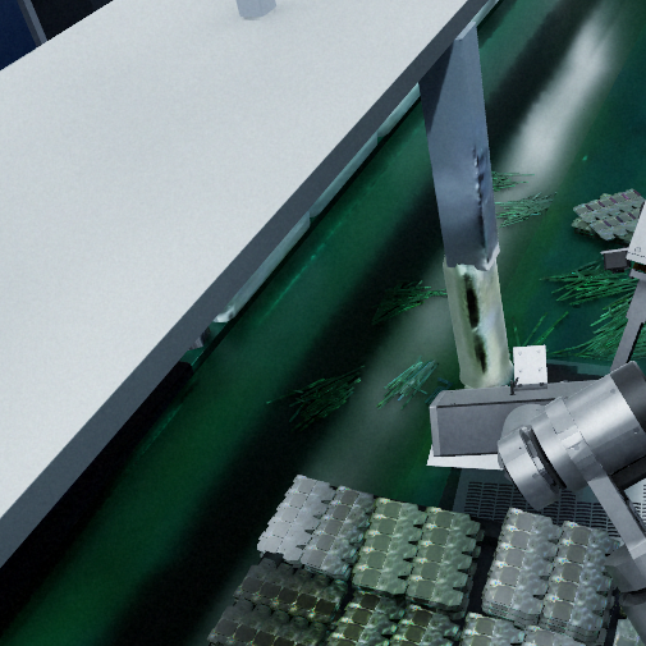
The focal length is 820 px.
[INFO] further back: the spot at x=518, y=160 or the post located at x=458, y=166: The spot at x=518, y=160.
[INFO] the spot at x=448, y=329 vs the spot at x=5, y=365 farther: The spot at x=448, y=329.
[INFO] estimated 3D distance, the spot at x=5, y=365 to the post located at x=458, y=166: 21.3 in.
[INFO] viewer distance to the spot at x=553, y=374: 40.9 in.
